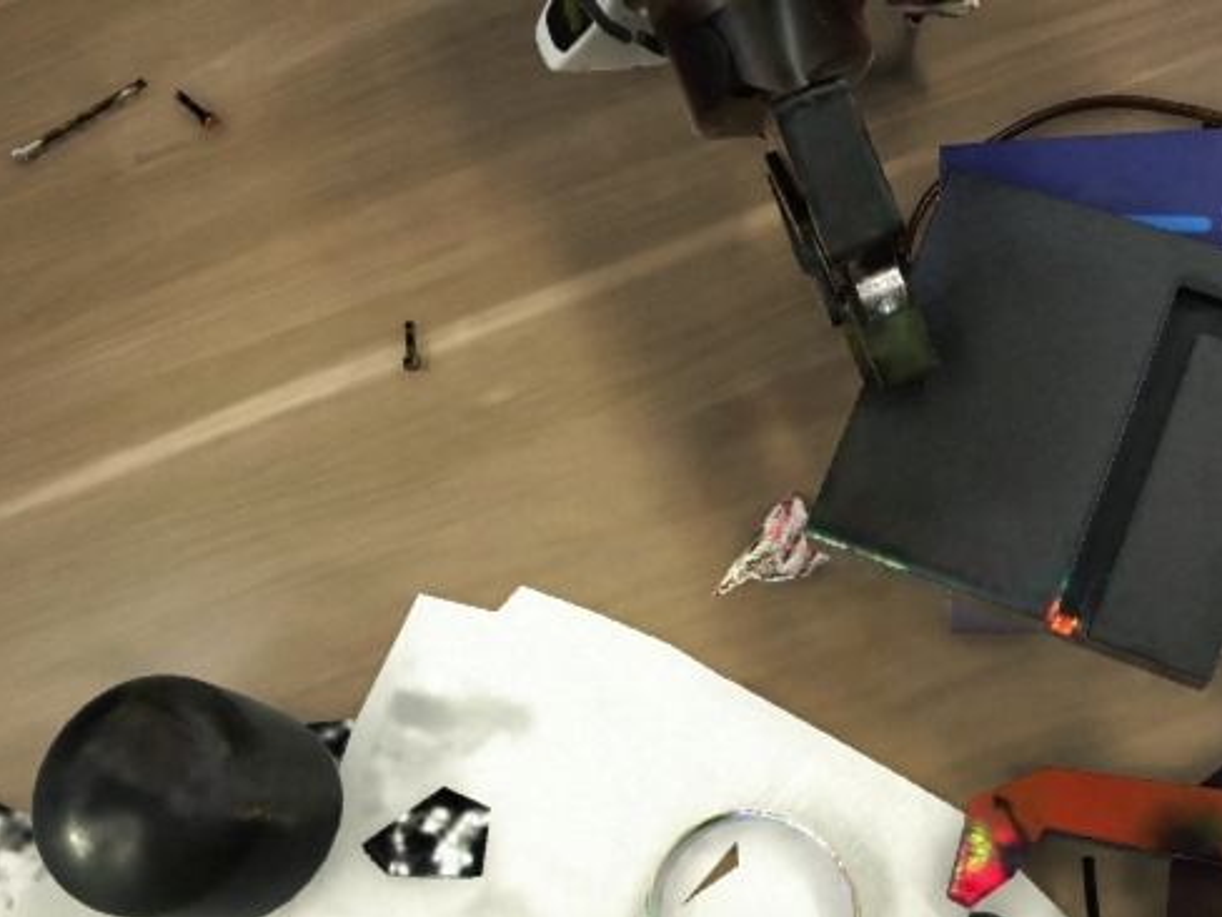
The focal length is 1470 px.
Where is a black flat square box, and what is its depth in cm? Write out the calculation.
Pixel: (1042, 492)
Opposite edges: (1002, 618), (1146, 223)
Apparent span = √((1146 - 1002)² + (618 - 223)²) = 420 px
True span ≈ 15.5 cm
Depth = focal length · true span / apparent span = 1470 · 15.5 / 420 = 54.2 cm
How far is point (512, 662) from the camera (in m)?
0.632
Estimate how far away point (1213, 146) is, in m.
0.557
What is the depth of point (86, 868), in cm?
52.8
